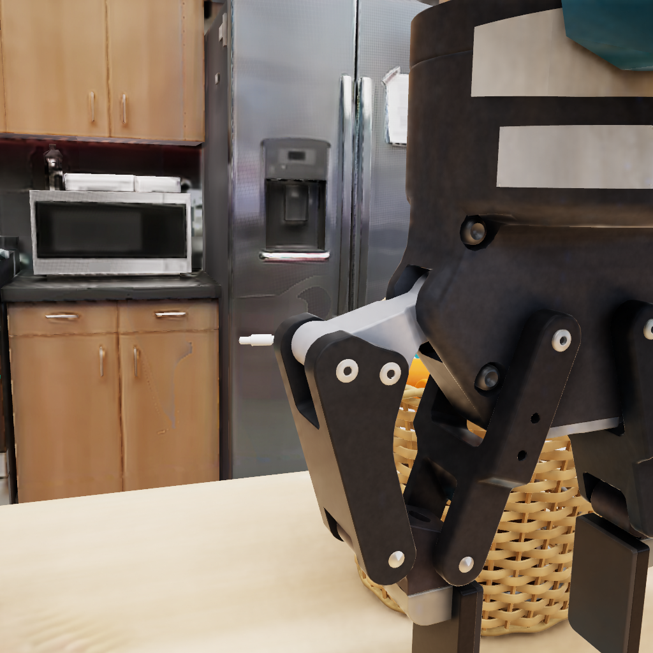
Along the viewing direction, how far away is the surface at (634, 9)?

0.120 metres, roughly.

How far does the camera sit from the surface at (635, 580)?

Roughly 0.191 metres.

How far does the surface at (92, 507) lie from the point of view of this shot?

Around 0.447 metres.

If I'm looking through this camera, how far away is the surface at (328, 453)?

The camera is 0.150 metres from the surface at (328, 453).

